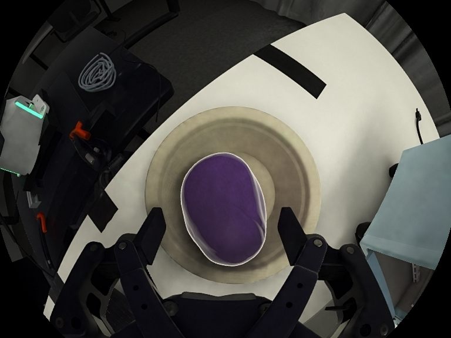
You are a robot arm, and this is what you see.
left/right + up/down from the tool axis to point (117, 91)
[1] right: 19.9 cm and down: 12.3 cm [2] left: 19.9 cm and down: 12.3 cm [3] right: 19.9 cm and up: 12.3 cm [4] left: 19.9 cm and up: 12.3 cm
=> [4]
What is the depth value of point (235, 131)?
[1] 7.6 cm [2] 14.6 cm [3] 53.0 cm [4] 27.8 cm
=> [2]
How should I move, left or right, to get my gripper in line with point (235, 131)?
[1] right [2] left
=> [1]
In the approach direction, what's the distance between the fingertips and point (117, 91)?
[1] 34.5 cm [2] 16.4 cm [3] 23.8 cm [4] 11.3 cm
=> [2]
